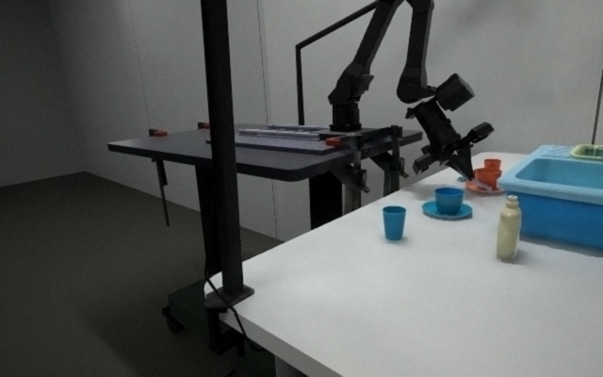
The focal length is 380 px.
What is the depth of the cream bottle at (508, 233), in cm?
58.1
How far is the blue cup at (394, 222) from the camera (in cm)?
69.5
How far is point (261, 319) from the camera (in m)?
0.466
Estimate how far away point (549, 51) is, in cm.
119.0
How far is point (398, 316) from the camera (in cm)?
46.0
